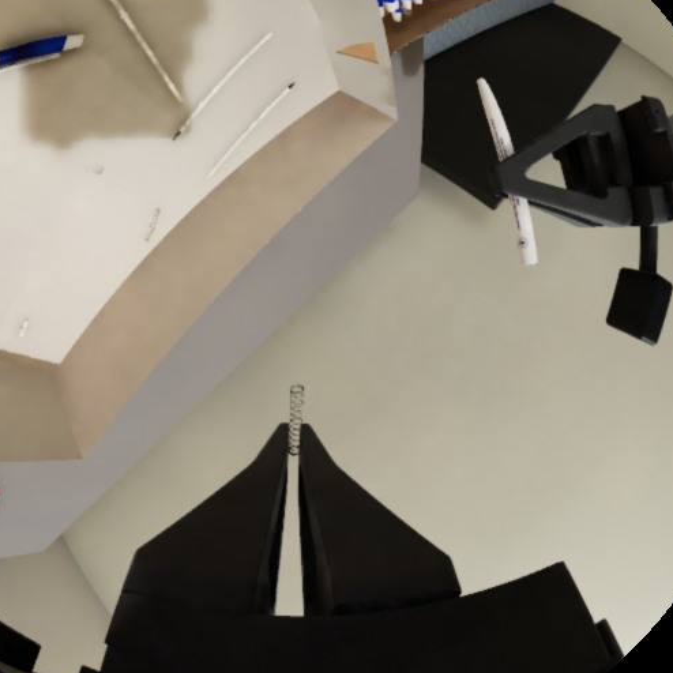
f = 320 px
Q1. Estimate how far from the lens the white pen barrel located at (518, 206) is.
A. 14.3cm
B. 27.4cm
A1. A

Q2. Which would the camera see as farther away: the spot at (384, 410) or the spot at (51, 202)?
A. the spot at (51, 202)
B. the spot at (384, 410)
A2. B

Q3. how much behind the spot at (2, 330) is the spot at (205, 485)
A. 41.0cm
B. 60.3cm
A3. A

Q4. How far does the spot at (369, 91) lie from the point of view of this shot?
A. 12.1cm
B. 37.7cm
C. 21.3cm
A4. C

Q5. distance from the spot at (576, 425) to the white pen barrel located at (518, 206)?
A. 24.9cm
B. 53.8cm
A5. B

